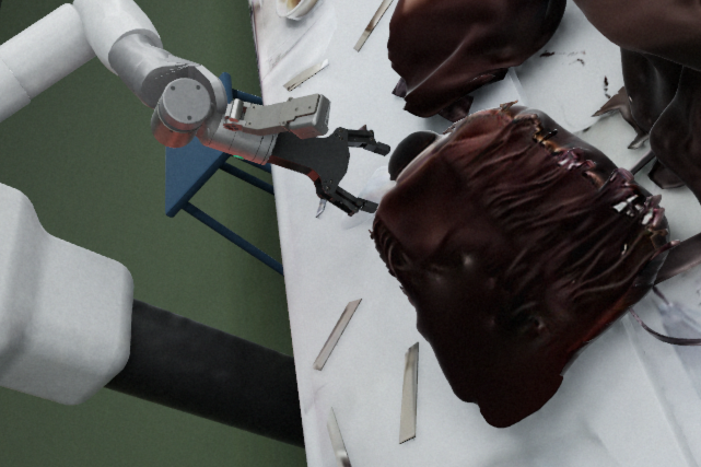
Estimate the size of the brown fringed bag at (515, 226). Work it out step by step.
Physical size ≈ 23.8 cm
Edge pixels: (418, 331), (591, 145)
Apparent size = √((591 − 418)² + (331 − 145)²) = 254 px
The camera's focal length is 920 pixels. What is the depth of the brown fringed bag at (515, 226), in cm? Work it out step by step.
Depth = focal length × physical size ÷ apparent size = 920 × 23.8 ÷ 254 = 86.2 cm
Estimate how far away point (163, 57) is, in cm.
112.0
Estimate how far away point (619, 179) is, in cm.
78.1
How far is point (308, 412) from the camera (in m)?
1.144
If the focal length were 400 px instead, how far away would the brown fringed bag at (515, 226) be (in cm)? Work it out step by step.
Depth = focal length × physical size ÷ apparent size = 400 × 23.8 ÷ 254 = 37.5 cm
